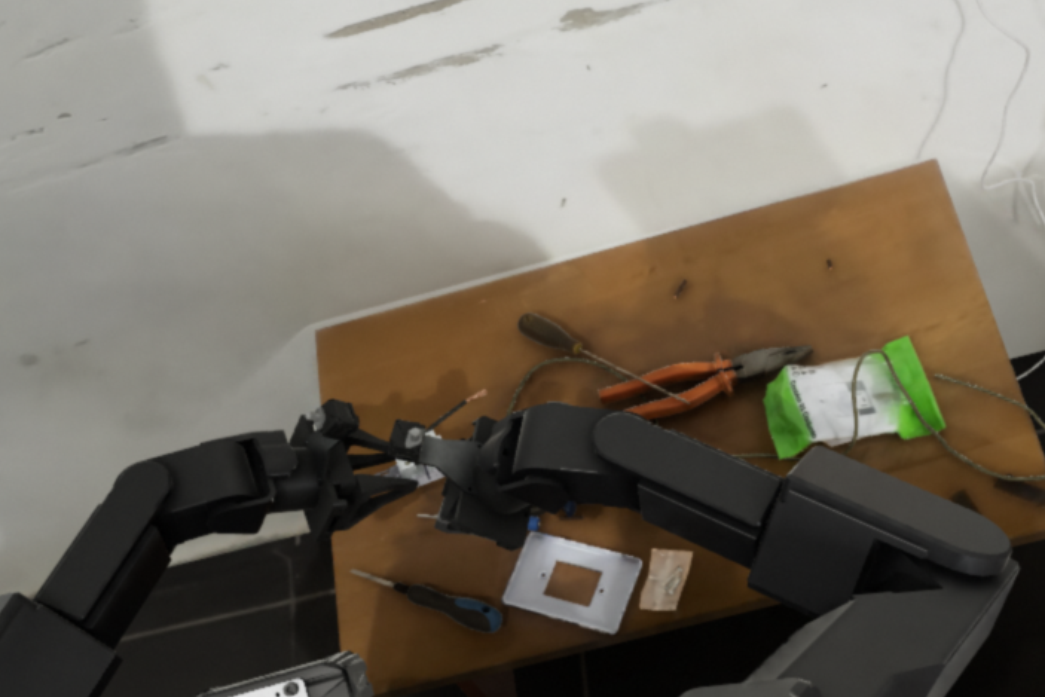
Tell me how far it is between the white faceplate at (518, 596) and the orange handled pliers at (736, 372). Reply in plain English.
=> Straight-line distance, the white faceplate at (518, 596) to the orange handled pliers at (736, 372): 31 centimetres.
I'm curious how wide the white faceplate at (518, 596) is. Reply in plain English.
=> The white faceplate at (518, 596) measures 8 centimetres across.
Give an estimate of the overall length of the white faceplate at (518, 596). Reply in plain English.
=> At its longest, the white faceplate at (518, 596) measures roughly 12 centimetres.
